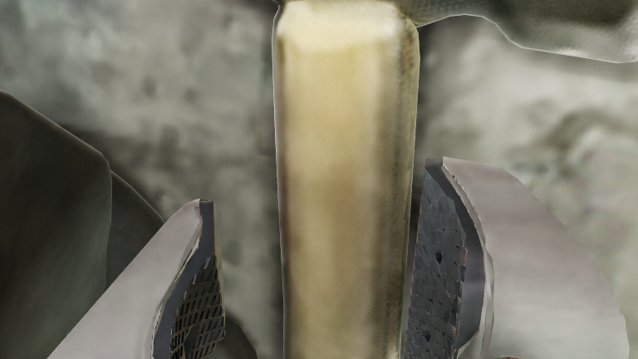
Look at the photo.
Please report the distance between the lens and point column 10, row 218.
11.0 centimeters.

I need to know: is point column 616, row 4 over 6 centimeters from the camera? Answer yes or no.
Yes.

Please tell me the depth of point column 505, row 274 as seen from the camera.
8.4 centimeters.

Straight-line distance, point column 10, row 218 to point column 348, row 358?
7.1 centimeters.

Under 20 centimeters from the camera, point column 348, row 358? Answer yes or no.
Yes.

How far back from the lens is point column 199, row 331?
11.4 centimeters.

